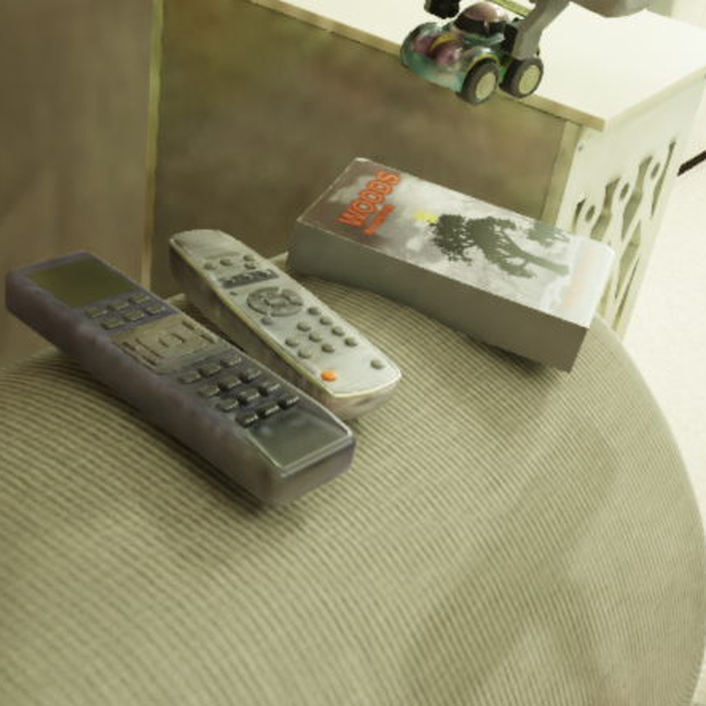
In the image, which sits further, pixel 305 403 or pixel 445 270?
pixel 445 270

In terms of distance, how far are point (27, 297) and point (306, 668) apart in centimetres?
22.5

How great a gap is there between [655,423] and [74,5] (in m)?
0.649

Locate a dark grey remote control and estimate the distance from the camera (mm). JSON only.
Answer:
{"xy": [287, 447], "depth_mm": 492}

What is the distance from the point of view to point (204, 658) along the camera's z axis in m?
0.439

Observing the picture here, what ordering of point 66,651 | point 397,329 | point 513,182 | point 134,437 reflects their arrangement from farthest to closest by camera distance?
1. point 513,182
2. point 397,329
3. point 134,437
4. point 66,651

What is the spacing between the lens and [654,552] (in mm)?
681

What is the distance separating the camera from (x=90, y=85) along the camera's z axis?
110.2cm

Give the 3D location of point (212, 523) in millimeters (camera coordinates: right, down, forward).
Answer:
(-58, 71, 486)

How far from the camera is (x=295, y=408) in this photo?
1.694ft

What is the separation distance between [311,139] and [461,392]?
37.1 centimetres

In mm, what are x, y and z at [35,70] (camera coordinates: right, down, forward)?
(-285, -254, 1042)

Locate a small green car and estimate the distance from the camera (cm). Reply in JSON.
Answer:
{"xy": [478, 27], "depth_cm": 69.9}

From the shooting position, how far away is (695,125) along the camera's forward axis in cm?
250.6

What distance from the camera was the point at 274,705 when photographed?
0.451m

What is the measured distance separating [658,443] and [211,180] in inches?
18.67

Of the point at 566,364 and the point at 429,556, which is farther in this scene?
the point at 566,364

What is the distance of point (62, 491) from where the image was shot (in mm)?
475

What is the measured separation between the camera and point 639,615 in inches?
26.01

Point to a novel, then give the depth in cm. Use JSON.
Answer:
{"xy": [419, 249], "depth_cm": 66.4}
